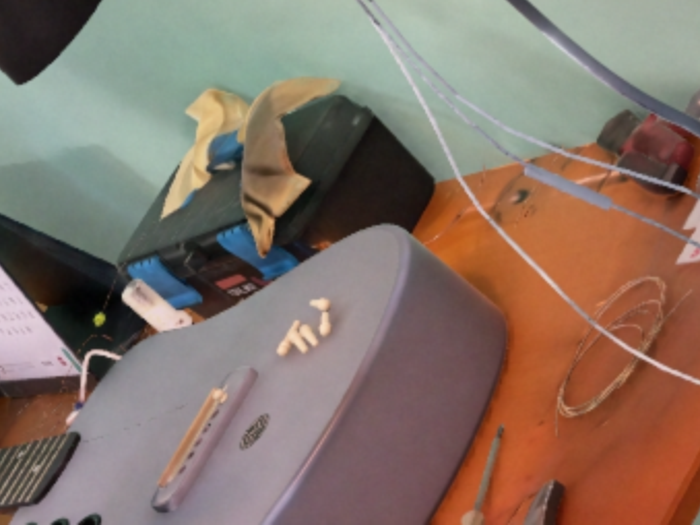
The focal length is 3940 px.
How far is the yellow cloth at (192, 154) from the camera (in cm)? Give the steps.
Actual span ≈ 9.2 cm
Edges: (165, 201), (228, 93)
Span in the image = √((228 − 165)² + (201 − 93)²) = 125 px
Depth = focal length × actual span / span in the image = 3940 × 9.2 / 125 = 290.0 cm
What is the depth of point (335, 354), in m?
2.39
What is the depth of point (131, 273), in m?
2.82
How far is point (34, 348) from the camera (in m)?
3.07
